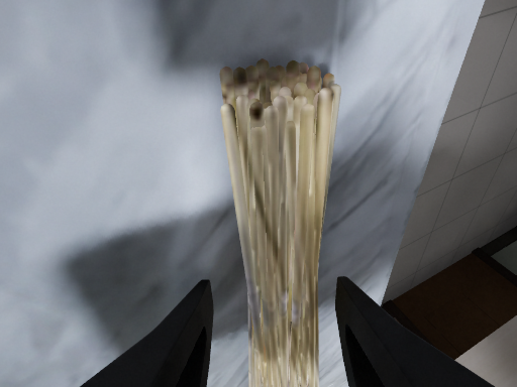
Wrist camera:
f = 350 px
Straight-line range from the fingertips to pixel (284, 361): 5 cm.
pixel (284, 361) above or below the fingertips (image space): Below.
